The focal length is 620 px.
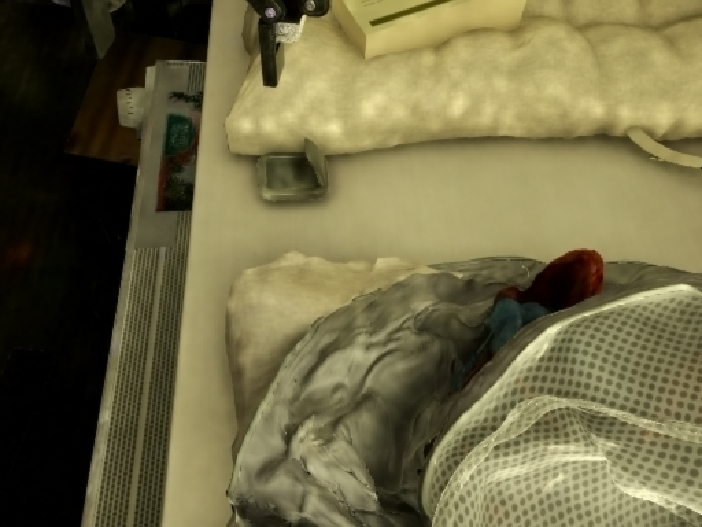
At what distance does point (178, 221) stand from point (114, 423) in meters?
0.233

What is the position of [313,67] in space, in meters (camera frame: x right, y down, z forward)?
(-0.027, -0.140, 0.444)

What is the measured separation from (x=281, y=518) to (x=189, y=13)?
5.547 feet

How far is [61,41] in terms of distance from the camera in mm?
1682

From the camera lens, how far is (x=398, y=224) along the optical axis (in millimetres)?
454

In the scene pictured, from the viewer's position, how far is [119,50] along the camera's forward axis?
1.435 meters

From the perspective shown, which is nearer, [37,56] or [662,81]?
[662,81]

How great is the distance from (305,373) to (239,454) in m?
0.056

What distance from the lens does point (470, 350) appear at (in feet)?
1.052

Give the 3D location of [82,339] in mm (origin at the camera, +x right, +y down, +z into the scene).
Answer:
(-518, 147, 1201)

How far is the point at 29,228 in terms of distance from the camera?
133.8cm

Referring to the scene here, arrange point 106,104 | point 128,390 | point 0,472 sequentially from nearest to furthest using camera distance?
point 128,390
point 0,472
point 106,104

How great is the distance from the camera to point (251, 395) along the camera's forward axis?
1.046 feet

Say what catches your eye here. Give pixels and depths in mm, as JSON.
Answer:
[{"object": "small square tray", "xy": [272, 166], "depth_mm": 473}]

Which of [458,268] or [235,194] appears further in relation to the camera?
[235,194]

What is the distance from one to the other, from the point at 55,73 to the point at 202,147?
4.468 feet

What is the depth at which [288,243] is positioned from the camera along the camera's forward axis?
1.440 feet

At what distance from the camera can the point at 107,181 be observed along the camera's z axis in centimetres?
131.0
